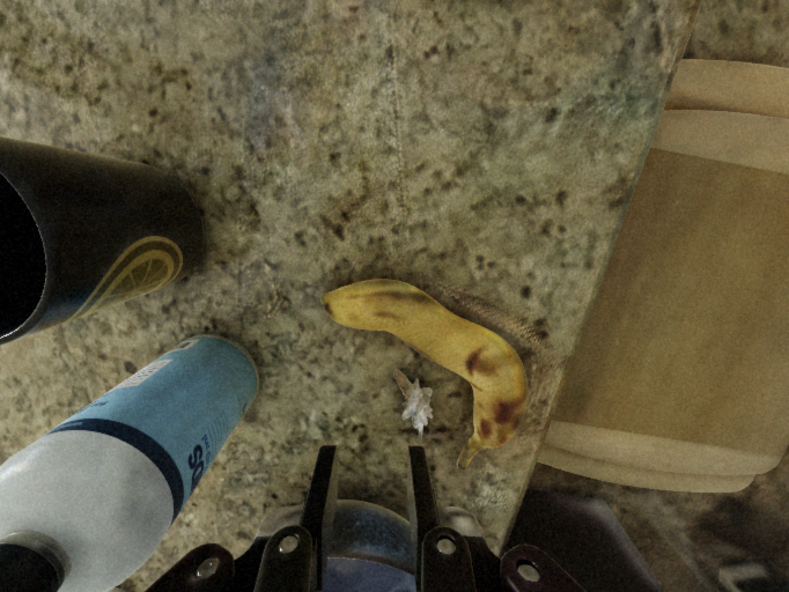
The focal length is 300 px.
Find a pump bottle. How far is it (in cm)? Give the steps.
Pixel: (163, 448)
Edge pixels: (81, 409), (165, 534)
Apparent size = √((165 - 81)² + (534 - 409)²) = 151 px
Real size ≈ 6.5 cm
Depth = focal length × real size / apparent size = 300 × 6.5 / 151 = 12.9 cm
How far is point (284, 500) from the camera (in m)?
0.26
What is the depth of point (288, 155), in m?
0.20
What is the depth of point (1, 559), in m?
0.10
